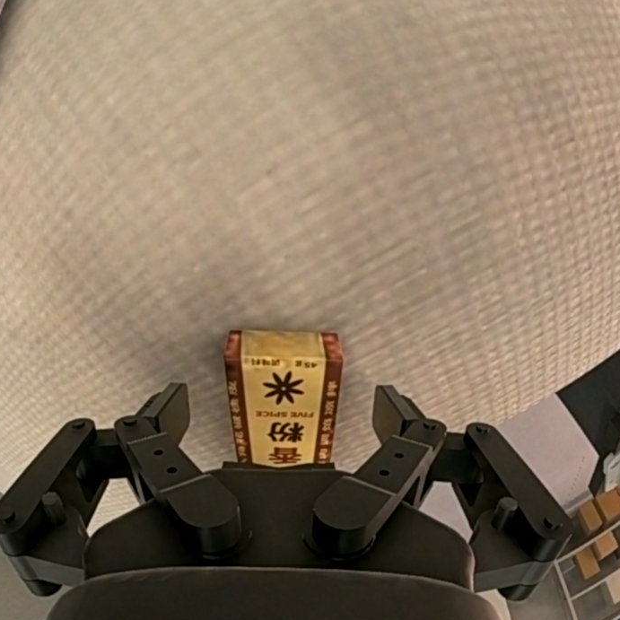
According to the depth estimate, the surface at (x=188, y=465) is 3 inches from the camera.
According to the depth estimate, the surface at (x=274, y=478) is 3 inches from the camera.
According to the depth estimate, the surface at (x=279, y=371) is 6 inches from the camera.
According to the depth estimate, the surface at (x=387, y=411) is 5 inches from the camera.
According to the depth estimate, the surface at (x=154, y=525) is 2 inches from the camera.
